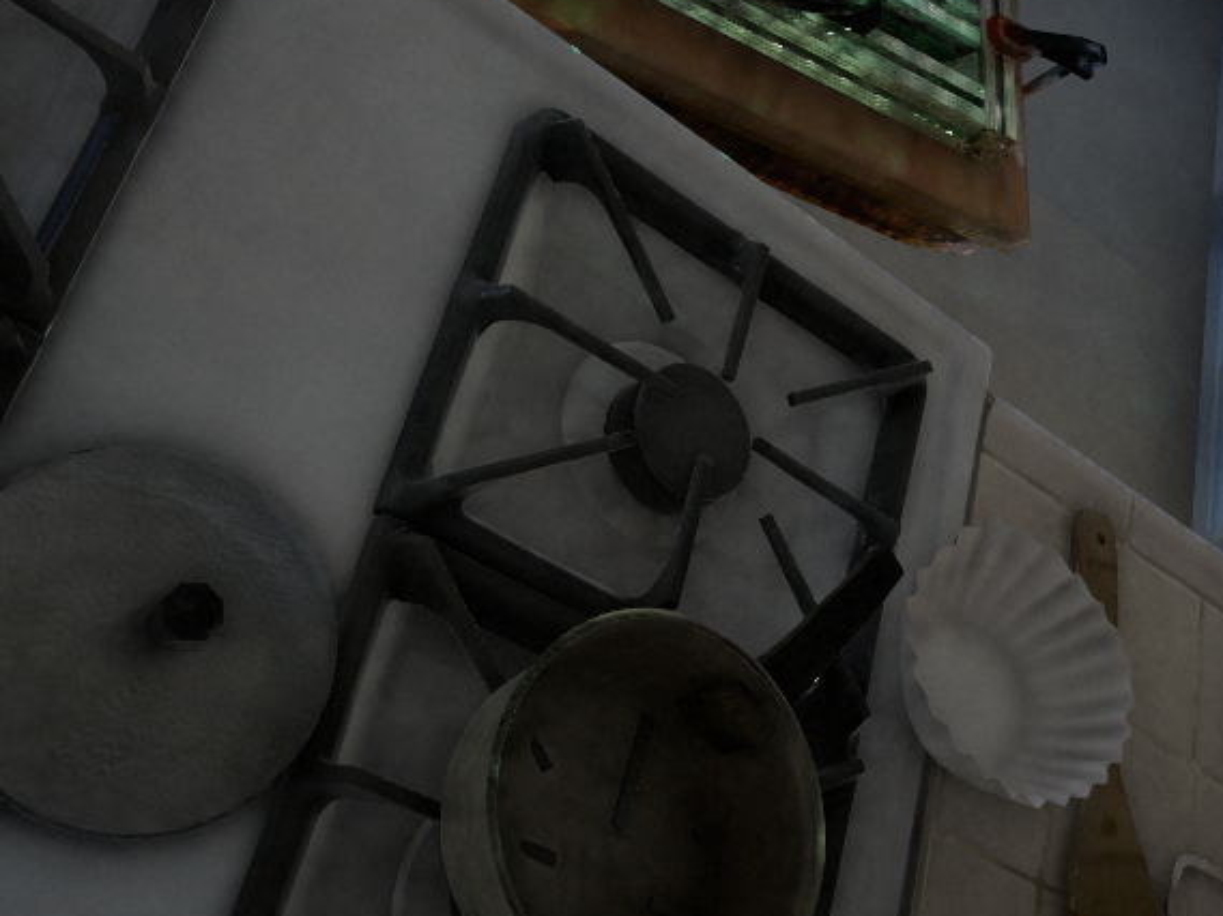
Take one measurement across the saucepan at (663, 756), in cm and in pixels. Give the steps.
True span ≈ 14.8 cm
Opposite edges: (479, 708), (820, 798)
Span in the image = √((820 - 479)² + (798 - 708)²) = 353 px
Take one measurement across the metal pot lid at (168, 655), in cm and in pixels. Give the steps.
True span ≈ 14.1 cm
Opposite edges: (168, 449), (168, 835)
Span in the image = 835 - 449 = 386 px
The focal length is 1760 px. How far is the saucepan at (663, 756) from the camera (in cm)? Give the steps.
Distance = focal length × true span / span in the image = 1760 × 14.8 / 353 = 73.8 cm
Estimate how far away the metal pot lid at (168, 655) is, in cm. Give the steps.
Distance = focal length × true span / span in the image = 1760 × 14.1 / 386 = 64.3 cm
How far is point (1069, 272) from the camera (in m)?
2.700
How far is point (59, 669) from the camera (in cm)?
59.8
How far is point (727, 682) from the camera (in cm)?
72.9
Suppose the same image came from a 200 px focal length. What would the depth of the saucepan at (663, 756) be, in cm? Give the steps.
Distance = focal length × true span / span in the image = 200 × 14.8 / 353 = 8.4 cm
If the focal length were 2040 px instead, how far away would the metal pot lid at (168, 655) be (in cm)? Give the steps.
Distance = focal length × true span / span in the image = 2040 × 14.1 / 386 = 74.5 cm
